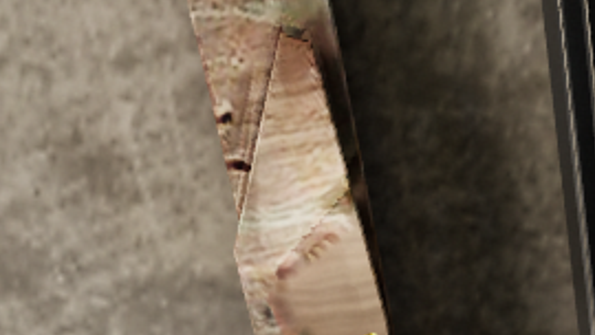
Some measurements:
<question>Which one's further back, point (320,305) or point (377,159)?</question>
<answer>Point (377,159)</answer>
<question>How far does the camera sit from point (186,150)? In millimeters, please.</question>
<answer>Approx. 196 mm</answer>
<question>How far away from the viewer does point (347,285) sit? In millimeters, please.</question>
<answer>Approx. 168 mm</answer>
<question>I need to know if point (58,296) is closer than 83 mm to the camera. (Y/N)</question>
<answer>N</answer>
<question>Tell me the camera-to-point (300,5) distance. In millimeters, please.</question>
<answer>Approx. 174 mm</answer>
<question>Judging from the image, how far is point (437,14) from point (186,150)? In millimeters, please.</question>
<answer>Approx. 91 mm</answer>
